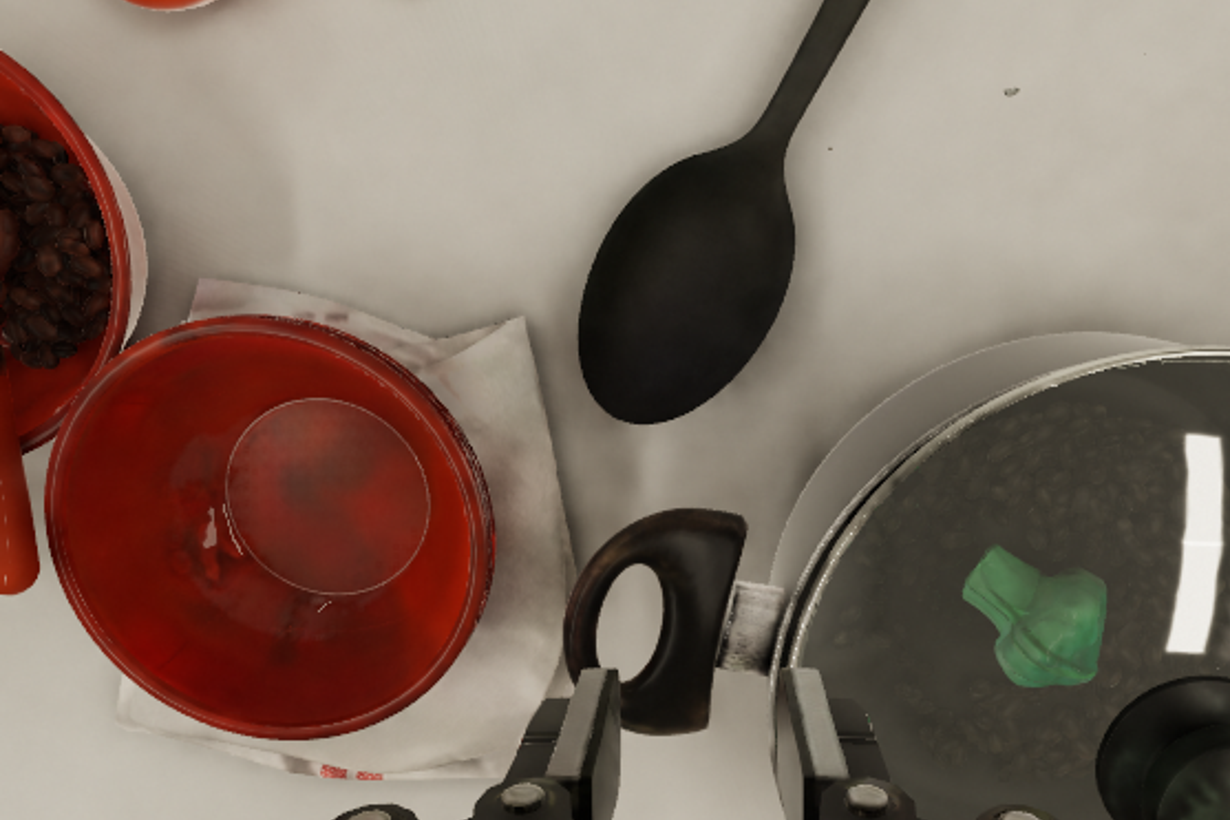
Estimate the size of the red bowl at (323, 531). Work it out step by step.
True size ≈ 16.2 cm
Edge pixels: (46, 528), (488, 528)
Size in the image = 488 − 46 = 442 px
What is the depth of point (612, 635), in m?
0.410
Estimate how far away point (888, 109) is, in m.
0.356
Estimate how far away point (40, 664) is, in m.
0.420
